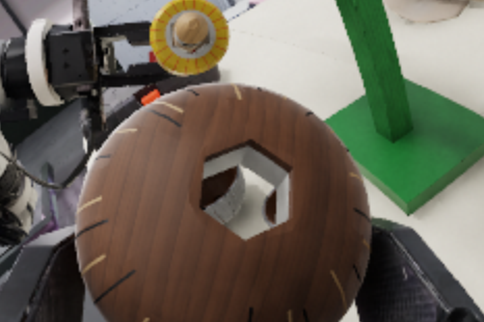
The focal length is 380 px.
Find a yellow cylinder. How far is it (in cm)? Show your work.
Location: (181, 63)
Edges: (151, 48), (227, 22)
Apparent span = sqrt((227 - 151)^2 + (48 - 22)^2) = 80 px
Real span ≈ 3.5 cm
Depth = focal length * real span / apparent span = 380 * 3.5 / 80 = 16.6 cm
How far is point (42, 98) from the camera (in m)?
0.248
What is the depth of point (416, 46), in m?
0.412
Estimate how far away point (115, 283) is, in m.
0.063
